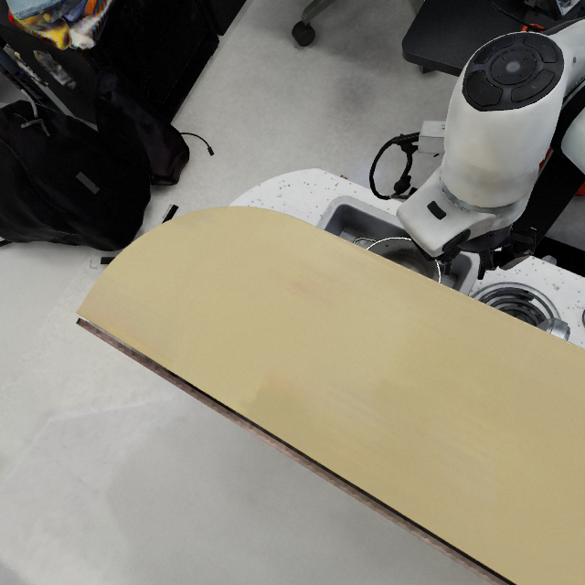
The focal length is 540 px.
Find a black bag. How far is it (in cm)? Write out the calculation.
Position in the image: (150, 133)
Opposite edges: (112, 151), (156, 110)
Size in pixels = √((156 − 112)² + (151 − 110)²) = 60 px
True size ≈ 16.3 cm
Depth = focal length × true size ÷ size in pixels = 540 × 16.3 ÷ 60 = 146.7 cm
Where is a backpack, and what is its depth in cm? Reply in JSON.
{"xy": [26, 173], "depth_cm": 133.0}
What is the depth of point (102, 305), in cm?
44.4
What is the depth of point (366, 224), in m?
0.893
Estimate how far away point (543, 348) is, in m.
0.361
